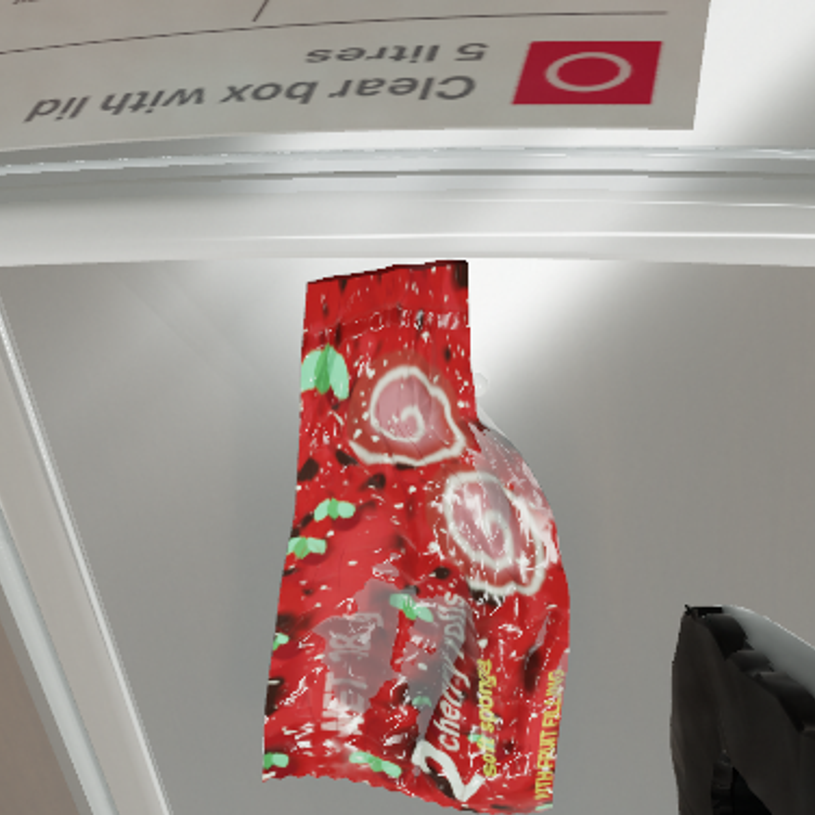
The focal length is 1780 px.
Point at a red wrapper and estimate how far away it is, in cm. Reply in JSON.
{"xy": [378, 419], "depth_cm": 27.9}
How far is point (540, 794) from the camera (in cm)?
33.4
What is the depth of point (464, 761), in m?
0.332
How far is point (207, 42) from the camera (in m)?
0.182
